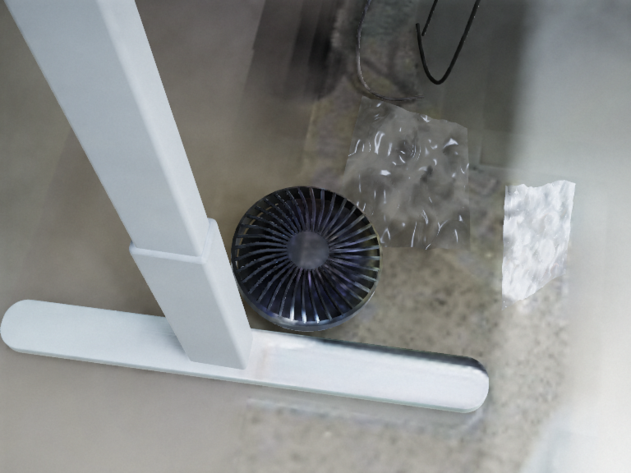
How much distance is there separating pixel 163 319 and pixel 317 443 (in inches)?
10.58

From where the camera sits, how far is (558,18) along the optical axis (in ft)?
4.716

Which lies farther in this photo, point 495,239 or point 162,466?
point 495,239

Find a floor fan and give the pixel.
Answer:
[283, 253]

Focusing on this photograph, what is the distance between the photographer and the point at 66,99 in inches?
24.45

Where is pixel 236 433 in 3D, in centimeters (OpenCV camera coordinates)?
(-10.6, 26.3, 116.1)

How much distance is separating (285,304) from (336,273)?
81 millimetres

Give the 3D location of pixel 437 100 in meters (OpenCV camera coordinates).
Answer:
(0.193, -0.215, 1.377)

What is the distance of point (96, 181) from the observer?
1.338 metres

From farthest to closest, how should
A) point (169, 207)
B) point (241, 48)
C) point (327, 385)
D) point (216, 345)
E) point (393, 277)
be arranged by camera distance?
point (241, 48) > point (393, 277) > point (327, 385) > point (216, 345) > point (169, 207)

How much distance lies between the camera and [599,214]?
1.280 m

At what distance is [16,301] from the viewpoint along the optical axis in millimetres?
1256

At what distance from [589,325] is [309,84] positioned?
568 millimetres

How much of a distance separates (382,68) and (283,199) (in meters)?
0.315

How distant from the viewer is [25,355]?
122.0cm

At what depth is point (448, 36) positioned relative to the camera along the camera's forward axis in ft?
4.693

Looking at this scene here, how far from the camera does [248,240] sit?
1.223m

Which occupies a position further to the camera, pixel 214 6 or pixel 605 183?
pixel 214 6
